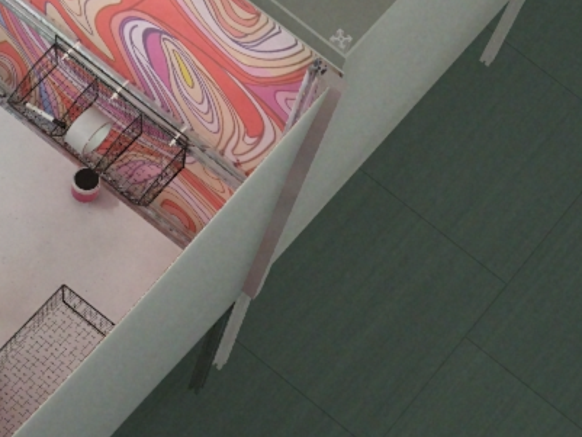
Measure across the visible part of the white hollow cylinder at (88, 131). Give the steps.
True span ~ 9.2 cm
Opposite edges: (74, 148), (104, 113)
Span in pixels = sqrt((104 - 74)**2 + (148 - 113)**2) = 46 px
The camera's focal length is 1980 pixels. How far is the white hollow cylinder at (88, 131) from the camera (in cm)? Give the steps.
Distance = focal length * true span / span in pixels = 1980 * 9.2 / 46 = 396.0 cm
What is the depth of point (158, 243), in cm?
424.8
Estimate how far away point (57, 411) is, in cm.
323.0
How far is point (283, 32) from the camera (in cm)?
347.6
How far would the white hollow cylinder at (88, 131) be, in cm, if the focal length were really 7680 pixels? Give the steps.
Distance = focal length * true span / span in pixels = 7680 * 9.2 / 46 = 1536.0 cm
